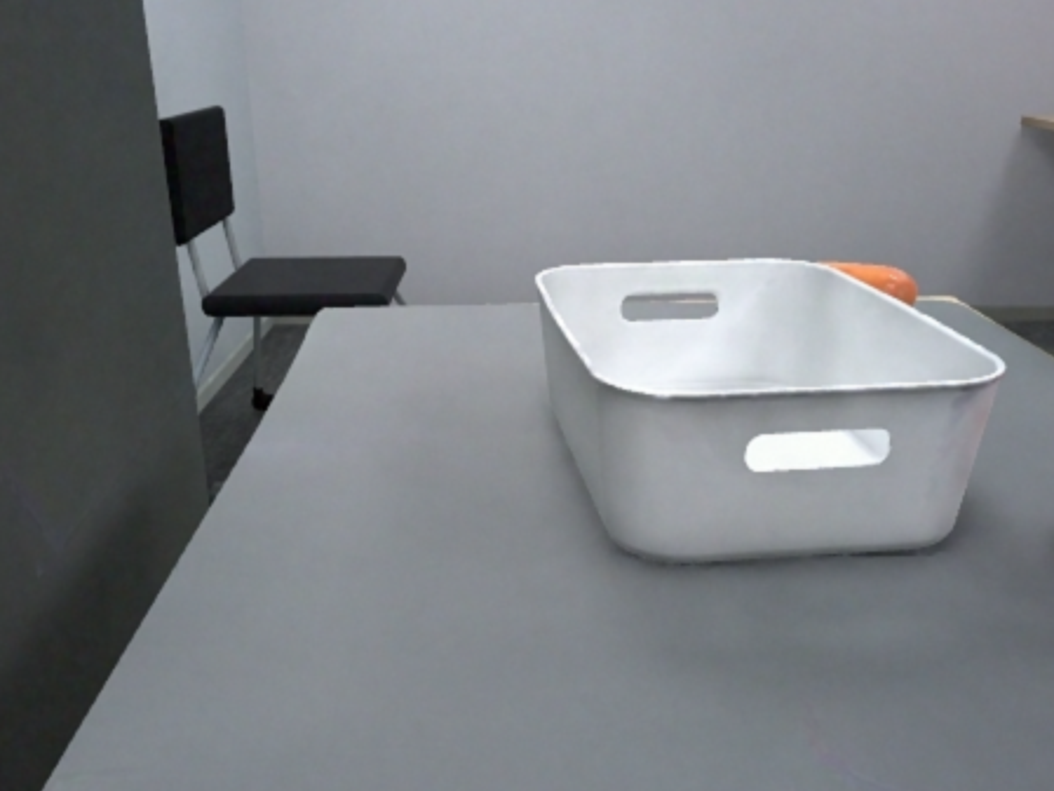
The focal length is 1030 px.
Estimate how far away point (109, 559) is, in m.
0.88
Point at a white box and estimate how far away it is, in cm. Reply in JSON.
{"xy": [820, 454], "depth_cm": 63.0}
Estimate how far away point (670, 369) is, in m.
0.74
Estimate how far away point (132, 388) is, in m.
0.94
